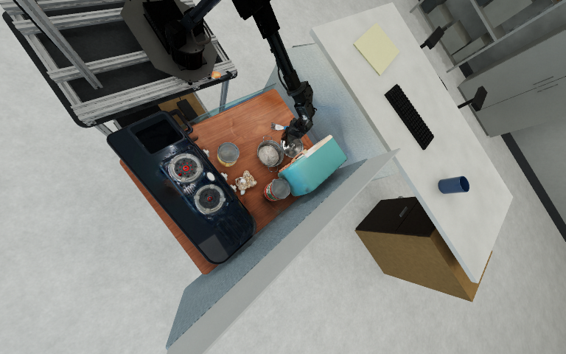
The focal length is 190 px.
depth reading for the silver pan seen at [273, 150] ... 70.8 centimetres
estimated depth of the blue mug seen at [455, 184] ... 90.8 centimetres
the teal toy microwave seen at [300, 172] depth estimate ... 56.1 centimetres
lens-to-dark blue toy stove seen at [154, 166] distance ... 51.9 centimetres
the keyboard seen at [419, 125] distance from lens ... 99.4 centimetres
true distance the tomato sauce can seen at [277, 189] to the teal toy microwave seen at [300, 172] ... 9.7 centimetres
closer to viewer the spot at pixel [467, 125] vs the tomato sauce can seen at [277, 189] ... the tomato sauce can seen at [277, 189]
